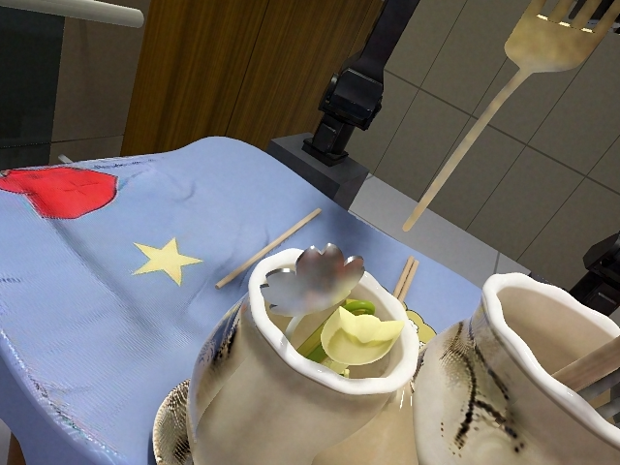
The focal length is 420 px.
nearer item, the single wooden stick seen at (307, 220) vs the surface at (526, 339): surface at (526, 339)
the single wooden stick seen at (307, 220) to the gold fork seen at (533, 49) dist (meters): 0.35
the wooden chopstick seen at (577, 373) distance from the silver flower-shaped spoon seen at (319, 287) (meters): 0.08
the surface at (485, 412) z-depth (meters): 0.14
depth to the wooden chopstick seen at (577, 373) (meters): 0.12
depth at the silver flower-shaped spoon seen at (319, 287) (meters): 0.11
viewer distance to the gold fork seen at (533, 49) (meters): 0.14
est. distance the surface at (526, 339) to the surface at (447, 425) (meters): 0.07
